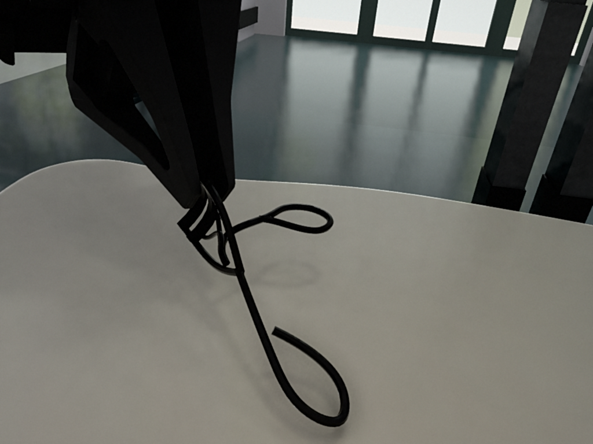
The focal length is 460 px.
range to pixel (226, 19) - 0.174 metres
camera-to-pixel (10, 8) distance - 0.177 metres
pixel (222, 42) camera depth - 0.172 metres
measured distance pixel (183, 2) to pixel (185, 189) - 0.074 metres
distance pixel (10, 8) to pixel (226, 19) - 0.083 metres
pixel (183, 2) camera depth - 0.178 metres
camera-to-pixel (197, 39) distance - 0.172 metres
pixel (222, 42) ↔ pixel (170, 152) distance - 0.046 metres
